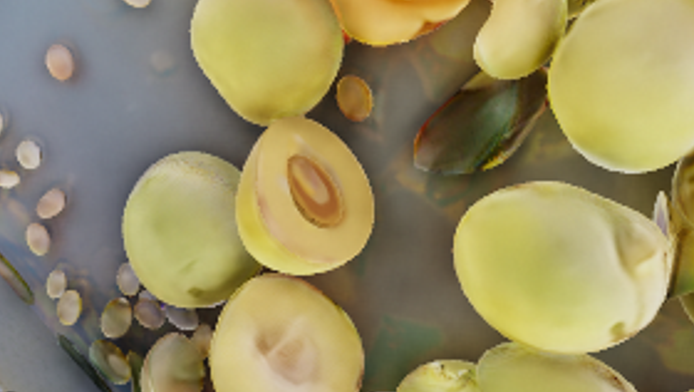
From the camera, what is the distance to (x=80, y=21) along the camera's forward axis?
29.7 cm

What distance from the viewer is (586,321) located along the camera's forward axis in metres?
0.260

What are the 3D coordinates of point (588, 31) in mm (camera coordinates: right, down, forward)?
(73, -52, 256)

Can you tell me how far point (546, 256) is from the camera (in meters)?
0.256

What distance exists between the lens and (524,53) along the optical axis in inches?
10.00

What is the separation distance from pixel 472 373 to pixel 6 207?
0.194 meters

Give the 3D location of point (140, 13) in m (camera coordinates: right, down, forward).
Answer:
(-0.083, -0.073, 0.298)

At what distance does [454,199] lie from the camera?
0.311 meters

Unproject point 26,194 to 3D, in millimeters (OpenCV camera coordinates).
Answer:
(-133, 0, 307)

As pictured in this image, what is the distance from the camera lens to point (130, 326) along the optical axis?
12.45 inches

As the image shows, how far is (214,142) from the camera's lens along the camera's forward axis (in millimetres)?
306

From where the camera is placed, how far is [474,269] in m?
0.273

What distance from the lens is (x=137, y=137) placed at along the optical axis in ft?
1.000
